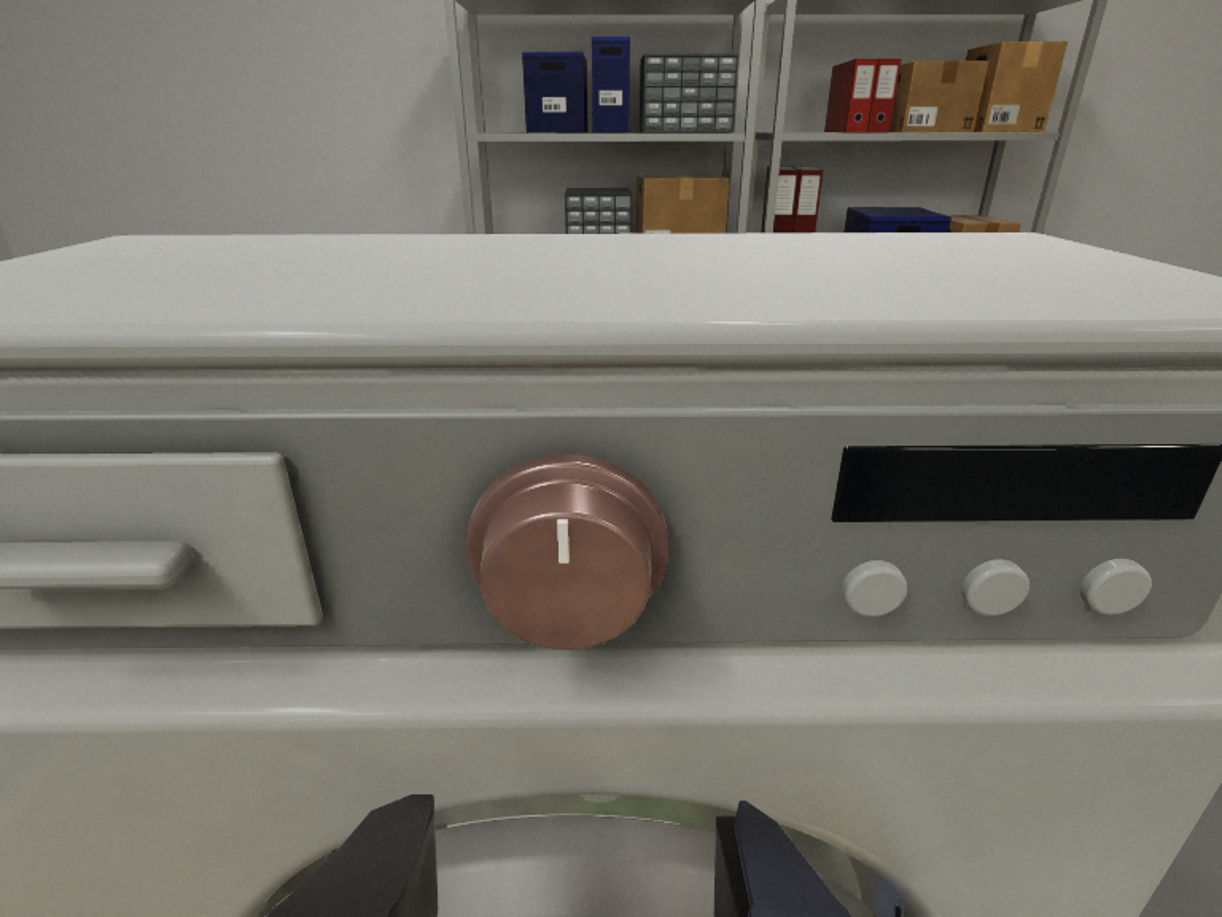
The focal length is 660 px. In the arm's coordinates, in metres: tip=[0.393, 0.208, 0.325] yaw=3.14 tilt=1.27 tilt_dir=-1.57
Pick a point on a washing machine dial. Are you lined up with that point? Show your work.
Washing machine dial: pixel (554, 516)
Where the gripper would land if lowered vertically: below the image
Offset right in the image ≈ -0.004 m
Offset up in the image ≈ 0.036 m
Image right, in the arm's axes = (cos(yaw), sin(yaw)) = (cos(3.14), sin(3.14)) = (-1.000, 0.002)
Image up, in the arm's axes = (-sin(yaw), cos(yaw)) = (-0.002, -1.000)
Move = offset right × image right + offset up × image up = -0.004 × (-1.000, 0.002) + 0.036 × (-0.002, -1.000) = (0.004, -0.036) m
New position = tip + move = (0.393, 0.208) + (0.004, -0.036) = (0.397, 0.172) m
Length of the move = √(0.004² + (-0.036)²) = 0.036 m
Lined up (within 0.02 m)? 0.036 ≥ 0.02, so no
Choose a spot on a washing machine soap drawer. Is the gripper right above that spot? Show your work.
Washing machine soap drawer: pixel (120, 507)
Where the gripper would land if lowered vertically: below the image
Offset right in the image ≈ -0.107 m
Offset up in the image ≈ 0.049 m
Image right, in the arm's axes = (cos(yaw), sin(yaw)) = (cos(3.14), sin(3.14)) = (-1.000, 0.002)
Image up, in the arm's axes = (-sin(yaw), cos(yaw)) = (-0.002, -1.000)
Move = offset right × image right + offset up × image up = -0.107 × (-1.000, 0.002) + 0.049 × (-0.002, -1.000) = (0.107, -0.049) m
New position = tip + move = (0.393, 0.208) + (0.107, -0.049) = (0.500, 0.159) m
Length of the move = √(0.107² + (-0.049)²) = 0.118 m
Lined up (within 0.02 m)? 0.118 ≥ 0.02, so no
